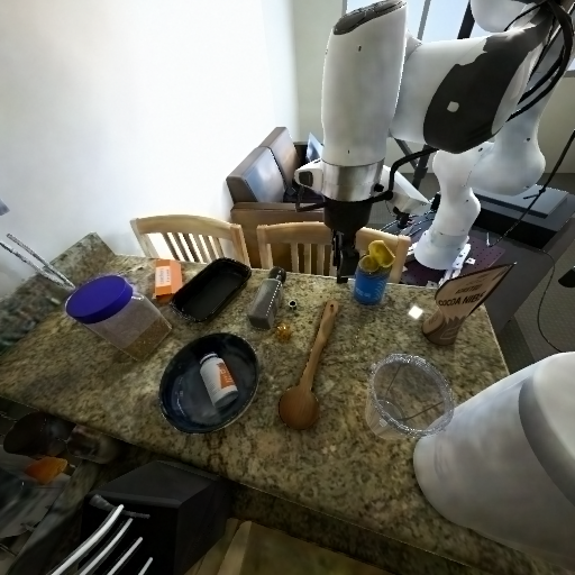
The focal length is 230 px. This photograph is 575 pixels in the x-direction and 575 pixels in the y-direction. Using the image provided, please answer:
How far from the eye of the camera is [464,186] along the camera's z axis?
0.664 metres

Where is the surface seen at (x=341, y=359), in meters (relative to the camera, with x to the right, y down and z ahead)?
(0.119, 0.158, 0.490)

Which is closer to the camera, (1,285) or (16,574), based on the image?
(16,574)

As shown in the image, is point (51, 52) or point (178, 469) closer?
point (178, 469)

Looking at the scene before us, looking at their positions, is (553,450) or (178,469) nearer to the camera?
(553,450)

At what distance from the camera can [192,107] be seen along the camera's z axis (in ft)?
3.807

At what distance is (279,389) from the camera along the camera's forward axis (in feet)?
1.521

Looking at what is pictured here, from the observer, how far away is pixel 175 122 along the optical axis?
107.0 centimetres

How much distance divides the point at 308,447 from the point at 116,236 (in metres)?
0.967

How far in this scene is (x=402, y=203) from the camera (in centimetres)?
31.2

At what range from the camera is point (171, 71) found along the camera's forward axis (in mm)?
1011

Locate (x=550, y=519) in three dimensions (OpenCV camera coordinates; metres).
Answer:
(0.179, 0.157, 0.153)

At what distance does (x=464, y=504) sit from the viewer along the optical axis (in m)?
0.241

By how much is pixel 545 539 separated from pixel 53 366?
862 millimetres

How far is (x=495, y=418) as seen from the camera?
191 millimetres

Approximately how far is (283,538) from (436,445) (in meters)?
0.314

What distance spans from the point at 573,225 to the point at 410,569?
1.472 m
